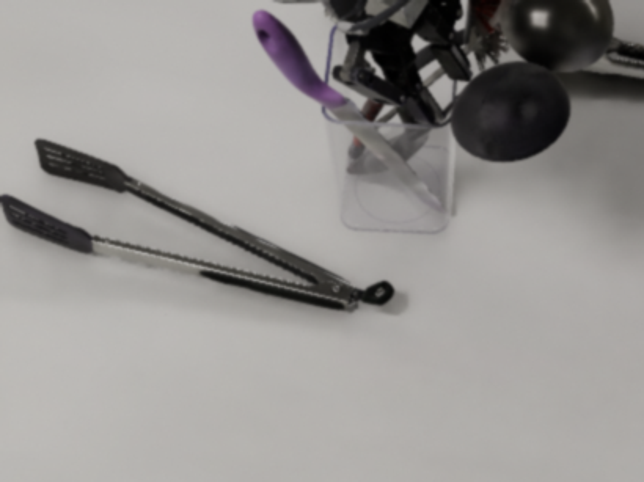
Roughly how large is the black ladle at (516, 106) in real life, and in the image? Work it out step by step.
True span ≈ 8.7 cm
Edges: (470, 153), (551, 72)
Span in the image = √((551 - 470)² + (153 - 72)²) = 115 px
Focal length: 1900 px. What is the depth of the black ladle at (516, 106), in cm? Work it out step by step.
Depth = focal length × true span / span in the image = 1900 × 8.7 / 115 = 143.7 cm
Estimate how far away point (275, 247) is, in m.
1.618
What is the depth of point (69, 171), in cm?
166.1
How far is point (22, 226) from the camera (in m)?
1.633
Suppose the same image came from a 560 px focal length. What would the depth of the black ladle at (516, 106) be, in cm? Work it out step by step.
Depth = focal length × true span / span in the image = 560 × 8.7 / 115 = 42.4 cm
